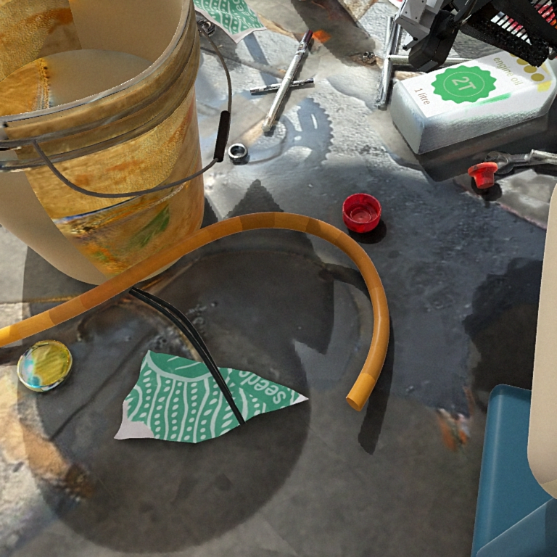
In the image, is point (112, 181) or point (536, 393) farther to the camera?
point (112, 181)

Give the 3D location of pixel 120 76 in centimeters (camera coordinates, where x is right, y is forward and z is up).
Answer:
(-16.1, 63.8, 20.5)

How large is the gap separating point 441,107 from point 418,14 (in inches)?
9.44

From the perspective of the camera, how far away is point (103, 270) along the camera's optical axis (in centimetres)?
63.0

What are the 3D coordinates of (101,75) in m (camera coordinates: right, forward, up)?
(-0.181, 0.640, 0.207)

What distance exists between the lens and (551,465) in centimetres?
30.6

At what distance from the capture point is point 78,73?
25.34 inches

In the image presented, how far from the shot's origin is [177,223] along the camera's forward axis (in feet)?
2.057

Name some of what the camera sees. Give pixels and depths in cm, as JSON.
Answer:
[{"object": "small yellow disc", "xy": [46, 374], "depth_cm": 61.9}, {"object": "small red plastic cap", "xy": [481, 170], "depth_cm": 70.8}, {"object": "open end spanner", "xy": [516, 159], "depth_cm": 74.0}, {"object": "orange hose", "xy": [71, 310], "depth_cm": 61.7}]

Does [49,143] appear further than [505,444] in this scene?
No

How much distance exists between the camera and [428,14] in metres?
0.505

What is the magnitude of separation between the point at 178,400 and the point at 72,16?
1.293ft

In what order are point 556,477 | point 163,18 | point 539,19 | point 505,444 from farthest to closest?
point 163,18 > point 505,444 > point 539,19 > point 556,477

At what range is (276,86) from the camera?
32.37 inches

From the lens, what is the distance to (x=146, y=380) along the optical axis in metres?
0.603

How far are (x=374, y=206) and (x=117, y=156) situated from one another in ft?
1.045

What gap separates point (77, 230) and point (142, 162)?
0.091 meters

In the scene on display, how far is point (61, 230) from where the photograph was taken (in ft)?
1.808
